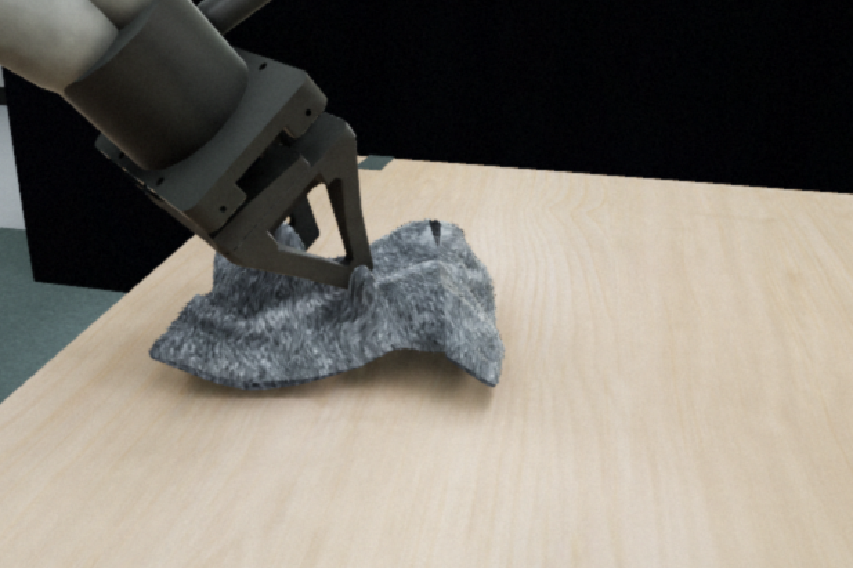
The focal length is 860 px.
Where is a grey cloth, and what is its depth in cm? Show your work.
Position in the image: (249, 344)
Edges: (185, 306), (494, 302)
Size in pixels = √((494 - 185)² + (306 - 302)²) = 309 px
True size ≈ 14.6 cm
Distance = focal length · true size / size in pixels = 860 · 14.6 / 309 = 40.6 cm
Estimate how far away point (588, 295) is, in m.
0.46
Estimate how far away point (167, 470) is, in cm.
32.4
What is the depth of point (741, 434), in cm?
34.5
